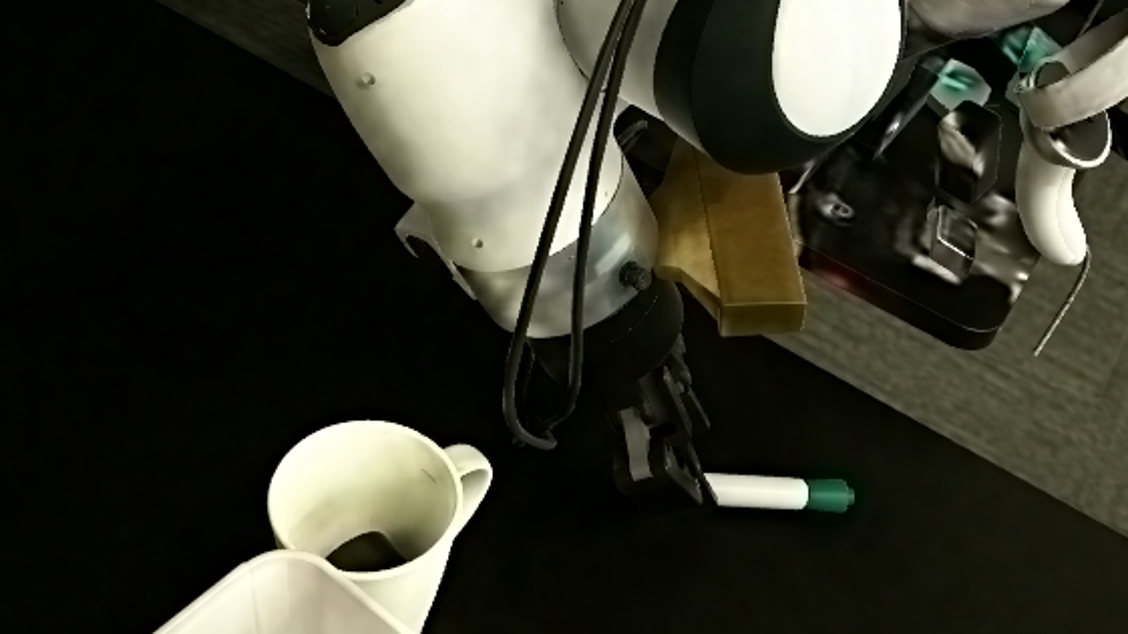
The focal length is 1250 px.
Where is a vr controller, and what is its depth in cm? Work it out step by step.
Position in the image: (1066, 105)
Edges: (1024, 229), (1122, 10)
Apparent span = sqrt((1122 - 1024)^2 + (229 - 10)^2) = 240 px
True span ≈ 14.3 cm
Distance = focal length * true span / apparent span = 1250 * 14.3 / 240 = 74.5 cm
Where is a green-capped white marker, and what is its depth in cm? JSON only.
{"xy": [763, 490], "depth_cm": 69.7}
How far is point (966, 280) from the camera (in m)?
0.803
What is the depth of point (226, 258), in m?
0.763
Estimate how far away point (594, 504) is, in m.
0.692
